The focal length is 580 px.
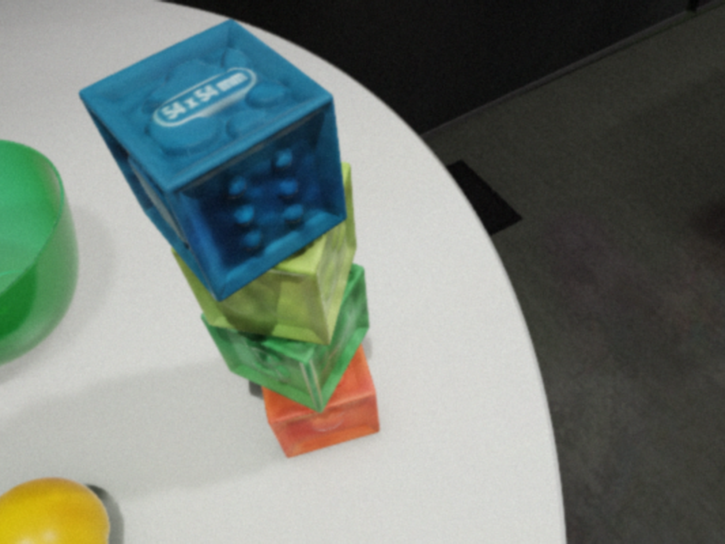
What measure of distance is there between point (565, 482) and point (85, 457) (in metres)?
0.892

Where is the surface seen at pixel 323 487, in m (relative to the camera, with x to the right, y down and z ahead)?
(-0.021, 0.116, 0.310)

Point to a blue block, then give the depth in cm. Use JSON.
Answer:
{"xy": [230, 102], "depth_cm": 16.6}

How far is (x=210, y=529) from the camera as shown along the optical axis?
0.301 metres

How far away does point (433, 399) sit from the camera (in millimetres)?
335

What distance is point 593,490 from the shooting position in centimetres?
99.7

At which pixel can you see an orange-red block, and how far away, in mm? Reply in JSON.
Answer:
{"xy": [359, 407], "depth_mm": 299}

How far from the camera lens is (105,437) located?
1.095 feet

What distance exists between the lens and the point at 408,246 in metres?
0.402

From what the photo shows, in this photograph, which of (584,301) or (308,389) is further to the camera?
(584,301)

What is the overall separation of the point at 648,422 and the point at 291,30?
0.989m

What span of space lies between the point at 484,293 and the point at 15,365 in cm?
30.1

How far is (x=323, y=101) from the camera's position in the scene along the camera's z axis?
16.1 cm

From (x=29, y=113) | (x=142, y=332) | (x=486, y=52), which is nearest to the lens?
(x=142, y=332)

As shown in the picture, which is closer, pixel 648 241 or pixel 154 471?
pixel 154 471

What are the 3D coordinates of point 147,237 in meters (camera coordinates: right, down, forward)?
(-0.156, -0.025, 0.421)

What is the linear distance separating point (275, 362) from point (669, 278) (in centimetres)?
120.9

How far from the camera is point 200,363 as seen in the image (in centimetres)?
35.8

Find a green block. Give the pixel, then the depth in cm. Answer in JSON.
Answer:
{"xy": [320, 365], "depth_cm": 26.1}

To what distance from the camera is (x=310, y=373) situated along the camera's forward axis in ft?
0.795
